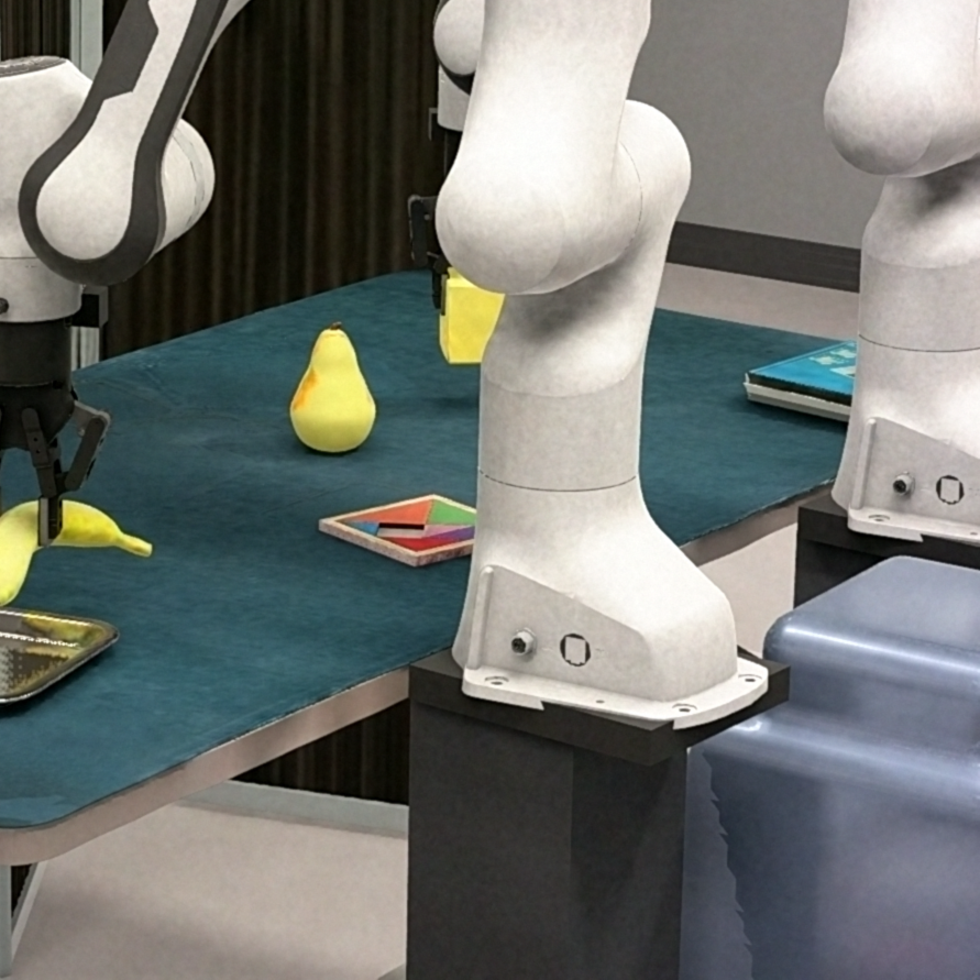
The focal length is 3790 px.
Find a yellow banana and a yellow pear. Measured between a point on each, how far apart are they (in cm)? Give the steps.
Yellow banana: at (8, 554), depth ≈ 266.3 cm
Yellow pear: at (344, 405), depth ≈ 318.2 cm
Difference in the image plane ≈ 25.0 cm
Depth difference = 318.2 − 266.3 = 51.9 cm
Distance = √(difference in the image plane² + depth difference²) = √(25.0² + 51.9²) = 57.6 cm
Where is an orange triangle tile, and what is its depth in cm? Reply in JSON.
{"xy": [406, 515], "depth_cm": 301.0}
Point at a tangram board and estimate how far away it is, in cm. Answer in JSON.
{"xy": [448, 552], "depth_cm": 292.6}
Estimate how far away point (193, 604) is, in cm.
281.3
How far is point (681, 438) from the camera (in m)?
3.27
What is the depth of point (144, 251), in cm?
253.9
